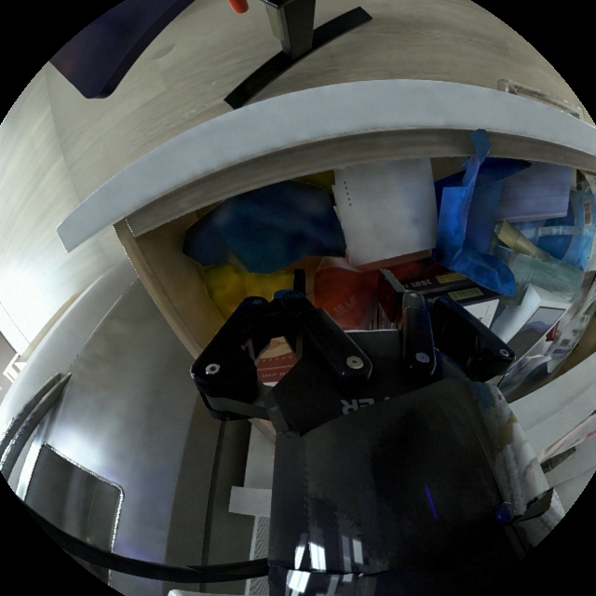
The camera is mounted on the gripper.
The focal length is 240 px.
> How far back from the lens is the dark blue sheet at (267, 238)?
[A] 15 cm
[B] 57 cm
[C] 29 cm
[A]
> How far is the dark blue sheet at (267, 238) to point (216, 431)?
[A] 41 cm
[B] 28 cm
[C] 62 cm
[B]
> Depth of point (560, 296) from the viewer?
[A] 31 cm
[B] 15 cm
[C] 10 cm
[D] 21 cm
[B]
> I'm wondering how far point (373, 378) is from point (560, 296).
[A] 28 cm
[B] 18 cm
[A]
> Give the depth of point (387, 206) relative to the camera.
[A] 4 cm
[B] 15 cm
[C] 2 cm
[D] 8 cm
[B]
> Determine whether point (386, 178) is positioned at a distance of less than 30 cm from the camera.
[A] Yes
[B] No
[A]
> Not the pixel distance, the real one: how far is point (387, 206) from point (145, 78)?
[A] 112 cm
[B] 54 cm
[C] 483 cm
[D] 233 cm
[A]
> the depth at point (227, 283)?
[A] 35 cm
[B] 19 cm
[B]
